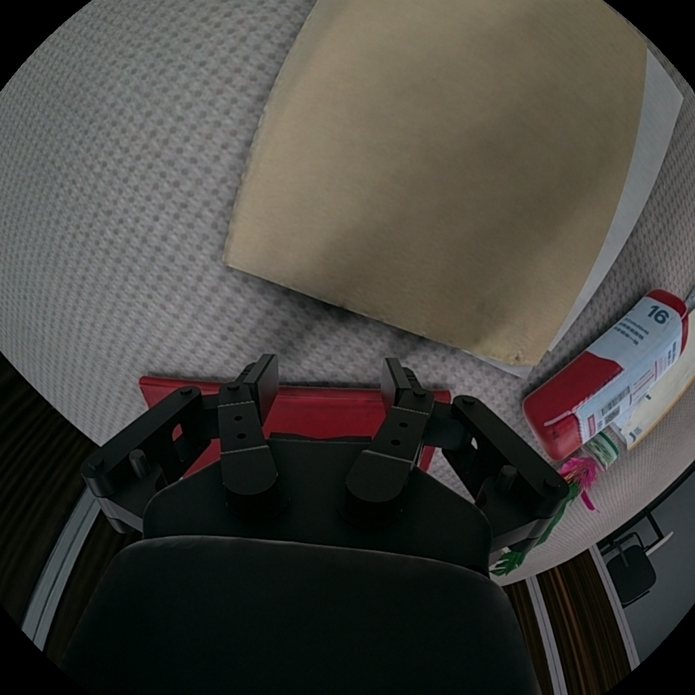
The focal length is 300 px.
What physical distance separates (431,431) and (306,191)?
0.114 m

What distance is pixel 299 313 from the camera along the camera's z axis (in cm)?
16.1

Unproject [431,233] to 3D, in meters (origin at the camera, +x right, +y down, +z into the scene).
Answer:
(0.040, -0.054, 0.129)

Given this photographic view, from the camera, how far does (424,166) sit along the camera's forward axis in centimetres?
11.3

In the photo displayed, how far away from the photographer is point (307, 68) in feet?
0.294

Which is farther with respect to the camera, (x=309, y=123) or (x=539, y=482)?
(x=309, y=123)

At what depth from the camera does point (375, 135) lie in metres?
0.107

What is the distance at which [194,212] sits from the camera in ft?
0.431

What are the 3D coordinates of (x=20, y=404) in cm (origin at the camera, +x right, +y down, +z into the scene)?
(-56.5, 9.9, 27.9)

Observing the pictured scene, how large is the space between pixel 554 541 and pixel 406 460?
1.928 ft

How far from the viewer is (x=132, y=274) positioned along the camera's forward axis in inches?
5.75

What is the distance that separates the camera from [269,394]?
0.443 ft

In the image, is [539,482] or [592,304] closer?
[539,482]

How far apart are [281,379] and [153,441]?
10.8 centimetres

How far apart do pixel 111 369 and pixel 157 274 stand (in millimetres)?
99

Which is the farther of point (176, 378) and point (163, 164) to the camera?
point (176, 378)

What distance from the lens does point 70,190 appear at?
11.4cm
